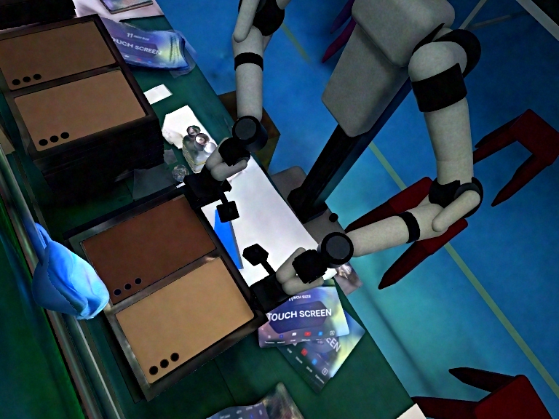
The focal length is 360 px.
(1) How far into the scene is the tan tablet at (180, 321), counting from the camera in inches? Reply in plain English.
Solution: The depth is 31.5 inches.
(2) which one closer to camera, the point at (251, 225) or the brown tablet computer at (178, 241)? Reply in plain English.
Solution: I'd say the brown tablet computer at (178, 241).
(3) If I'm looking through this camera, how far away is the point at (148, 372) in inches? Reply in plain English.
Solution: Approximately 29.5 inches.
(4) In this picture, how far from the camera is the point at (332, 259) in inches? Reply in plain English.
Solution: 26.9 inches or so.
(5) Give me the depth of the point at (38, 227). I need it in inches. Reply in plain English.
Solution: 26.7 inches.
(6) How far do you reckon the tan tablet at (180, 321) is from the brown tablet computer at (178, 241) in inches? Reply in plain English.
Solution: Roughly 7.4 inches.
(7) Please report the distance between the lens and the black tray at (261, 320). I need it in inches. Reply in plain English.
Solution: That's 32.6 inches.
